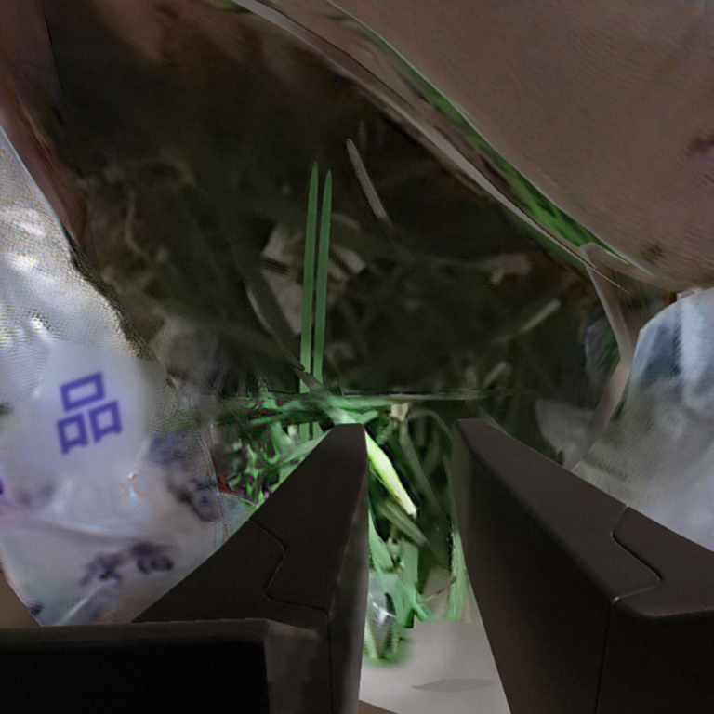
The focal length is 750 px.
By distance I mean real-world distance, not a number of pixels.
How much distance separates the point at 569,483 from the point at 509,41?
0.450ft

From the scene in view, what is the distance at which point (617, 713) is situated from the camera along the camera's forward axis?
6.0 cm

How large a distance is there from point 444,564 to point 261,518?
0.384m

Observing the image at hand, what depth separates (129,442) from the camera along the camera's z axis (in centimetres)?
34.0

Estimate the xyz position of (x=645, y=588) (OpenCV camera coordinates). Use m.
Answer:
(0.024, 0.019, 0.061)

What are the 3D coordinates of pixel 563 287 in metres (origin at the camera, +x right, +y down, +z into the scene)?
(0.128, -0.043, 0.463)

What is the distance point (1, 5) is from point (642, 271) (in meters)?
0.387

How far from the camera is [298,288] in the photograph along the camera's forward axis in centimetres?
44.3

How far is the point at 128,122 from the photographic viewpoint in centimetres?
46.8

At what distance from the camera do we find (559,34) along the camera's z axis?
0.577 ft

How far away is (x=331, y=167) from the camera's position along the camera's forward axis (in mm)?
449

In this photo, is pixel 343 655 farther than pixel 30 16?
No

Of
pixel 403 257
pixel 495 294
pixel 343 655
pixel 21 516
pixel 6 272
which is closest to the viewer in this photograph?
pixel 343 655

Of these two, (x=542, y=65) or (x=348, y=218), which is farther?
(x=348, y=218)

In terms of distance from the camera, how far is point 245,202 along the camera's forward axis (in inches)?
18.12

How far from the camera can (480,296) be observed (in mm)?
460

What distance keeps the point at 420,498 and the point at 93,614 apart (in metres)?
0.186
